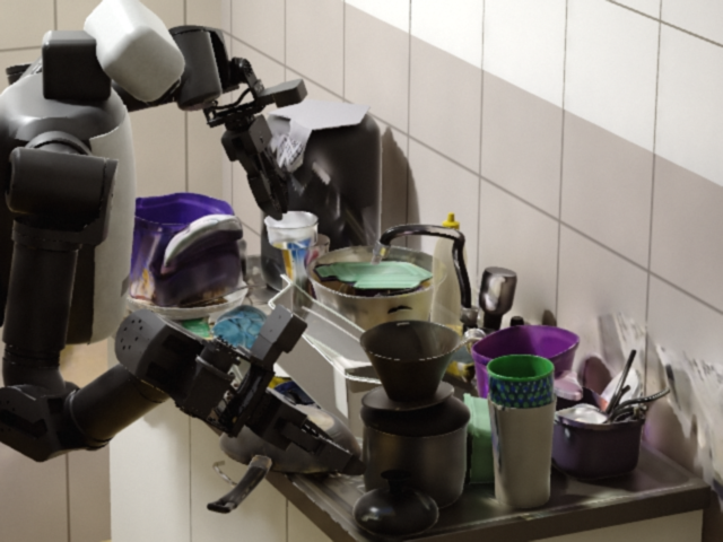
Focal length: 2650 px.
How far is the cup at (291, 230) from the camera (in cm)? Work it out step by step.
Physical size: about 8.3 cm
Edge pixels: (268, 230), (317, 230)
Apparent size = 317 - 268 = 49 px
Distance = focal length * physical size / apparent size = 2650 * 8.3 / 49 = 448.9 cm
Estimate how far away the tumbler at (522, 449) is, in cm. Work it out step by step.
Physical size: about 8.2 cm
Edge pixels: (492, 450), (551, 449)
Apparent size = sqrt((551 - 492)^2 + (450 - 449)^2) = 59 px
Distance = focal length * physical size / apparent size = 2650 * 8.2 / 59 = 368.3 cm
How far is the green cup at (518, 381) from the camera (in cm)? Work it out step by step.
Physical size: about 9.3 cm
Edge pixels: (488, 381), (554, 381)
Apparent size = 554 - 488 = 66 px
Distance = focal length * physical size / apparent size = 2650 * 9.3 / 66 = 373.4 cm
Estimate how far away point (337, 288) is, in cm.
450.0
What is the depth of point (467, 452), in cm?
377.2
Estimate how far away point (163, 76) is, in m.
3.61
